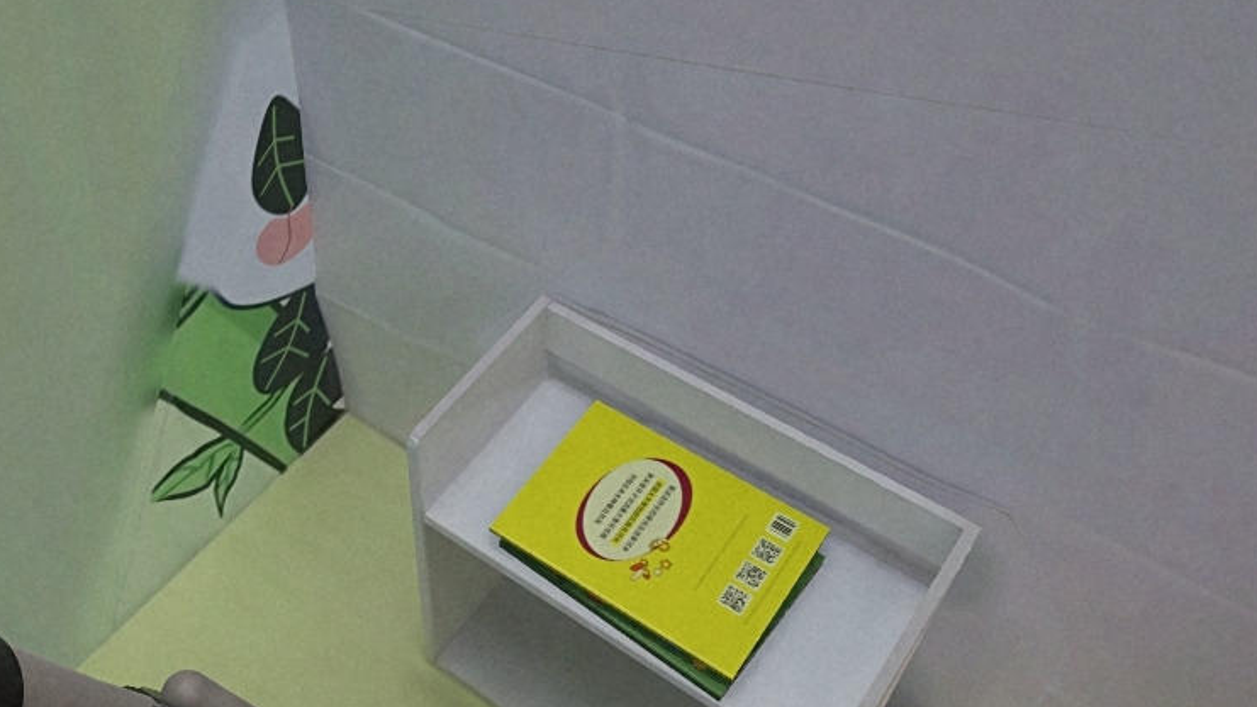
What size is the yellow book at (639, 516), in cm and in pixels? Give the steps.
Actual span ≈ 22.2 cm
Endpoints: (547, 459), (780, 605)
Apparent span = √((780 − 547)² + (605 − 459)²) = 275 px
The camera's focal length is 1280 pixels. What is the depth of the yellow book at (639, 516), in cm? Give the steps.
Depth = focal length × actual span / apparent span = 1280 × 22.2 / 275 = 103.3 cm
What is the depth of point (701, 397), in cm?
104.8
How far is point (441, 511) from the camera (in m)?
1.096
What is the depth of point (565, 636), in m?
1.315
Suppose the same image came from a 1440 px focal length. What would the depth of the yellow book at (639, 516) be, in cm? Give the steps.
Depth = focal length × actual span / apparent span = 1440 × 22.2 / 275 = 116.2 cm
